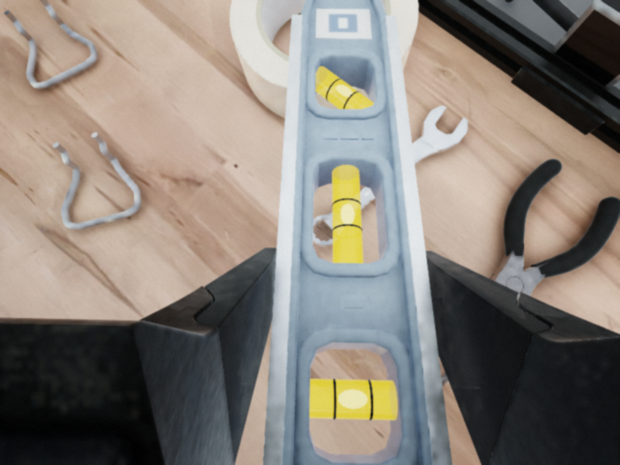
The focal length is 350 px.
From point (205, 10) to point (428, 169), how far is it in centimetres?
20.6

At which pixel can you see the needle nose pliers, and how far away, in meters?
[578, 253], 0.204 meters

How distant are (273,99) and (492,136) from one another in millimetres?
147

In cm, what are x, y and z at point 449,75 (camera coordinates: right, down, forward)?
(9.7, -11.0, 24.8)

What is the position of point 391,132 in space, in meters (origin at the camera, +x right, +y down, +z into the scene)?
(0.027, -0.033, 0.117)

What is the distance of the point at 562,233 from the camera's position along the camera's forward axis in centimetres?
22.0

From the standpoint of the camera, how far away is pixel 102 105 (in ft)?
0.839

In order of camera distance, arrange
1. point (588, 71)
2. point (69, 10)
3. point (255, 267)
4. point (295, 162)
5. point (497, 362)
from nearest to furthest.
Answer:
point (497, 362)
point (255, 267)
point (295, 162)
point (588, 71)
point (69, 10)

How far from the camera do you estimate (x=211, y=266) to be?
22.6cm

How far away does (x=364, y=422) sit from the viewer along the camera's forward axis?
7.93 inches

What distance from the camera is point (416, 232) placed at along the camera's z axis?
0.330ft

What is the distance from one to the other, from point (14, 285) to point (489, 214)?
30.9cm

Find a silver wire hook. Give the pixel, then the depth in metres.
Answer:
(55,79), 0.257 metres

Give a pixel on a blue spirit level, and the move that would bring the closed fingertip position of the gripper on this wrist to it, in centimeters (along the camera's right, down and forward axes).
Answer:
[345, 46], offset (0.2, -8.3, 2.6)

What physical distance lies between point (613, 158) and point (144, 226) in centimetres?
30.8

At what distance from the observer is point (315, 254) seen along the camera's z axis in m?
0.100

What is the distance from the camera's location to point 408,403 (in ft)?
0.274

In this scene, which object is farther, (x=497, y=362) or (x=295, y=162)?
(x=295, y=162)

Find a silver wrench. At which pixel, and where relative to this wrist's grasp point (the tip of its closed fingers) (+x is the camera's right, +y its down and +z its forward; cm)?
(437, 142), offset (7.1, -6.9, 11.8)

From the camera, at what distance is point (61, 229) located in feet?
0.775

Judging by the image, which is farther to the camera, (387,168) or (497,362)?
(387,168)
